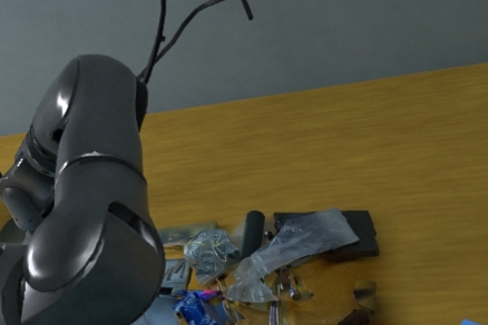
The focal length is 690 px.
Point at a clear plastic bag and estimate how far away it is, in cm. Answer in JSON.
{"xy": [210, 254], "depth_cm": 87.7}
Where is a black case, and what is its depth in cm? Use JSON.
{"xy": [363, 233], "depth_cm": 84.5}
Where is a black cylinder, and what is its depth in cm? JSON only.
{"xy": [249, 238], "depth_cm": 87.0}
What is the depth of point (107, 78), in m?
0.558
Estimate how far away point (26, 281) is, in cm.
45.2
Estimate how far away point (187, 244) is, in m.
0.902
